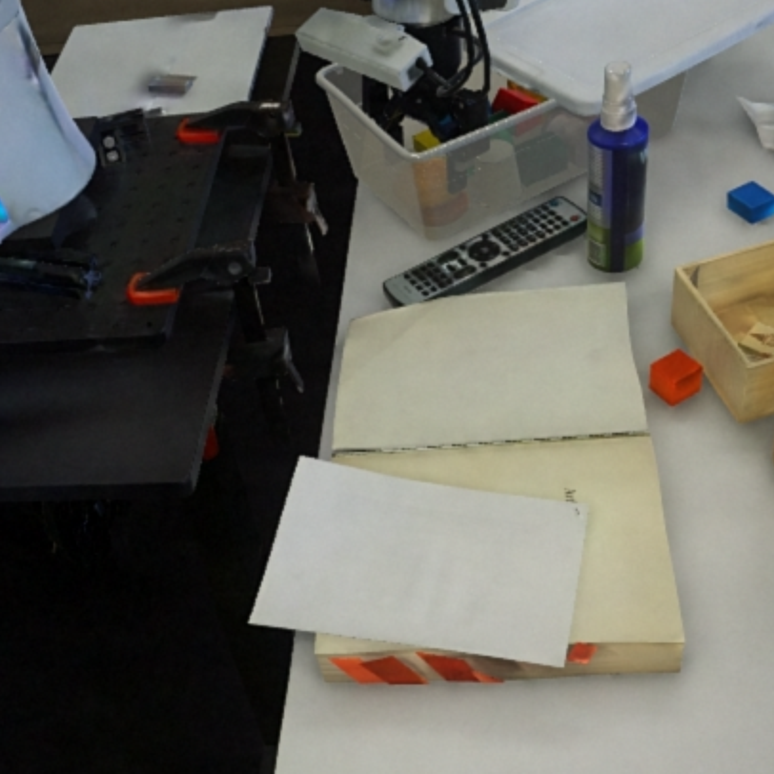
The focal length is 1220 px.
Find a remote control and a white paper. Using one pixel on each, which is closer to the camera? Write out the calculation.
Remote control: pixel (570, 222), depth ≈ 112.9 cm
White paper: pixel (508, 565), depth ≈ 84.4 cm
Compare the depths: 84.4 < 112.9
Answer: white paper
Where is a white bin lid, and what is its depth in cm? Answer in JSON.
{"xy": [681, 6], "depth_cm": 117.6}
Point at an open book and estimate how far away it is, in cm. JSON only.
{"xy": [441, 351], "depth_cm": 100.8}
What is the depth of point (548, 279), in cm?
111.1
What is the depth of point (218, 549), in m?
1.30
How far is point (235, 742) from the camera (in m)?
1.70
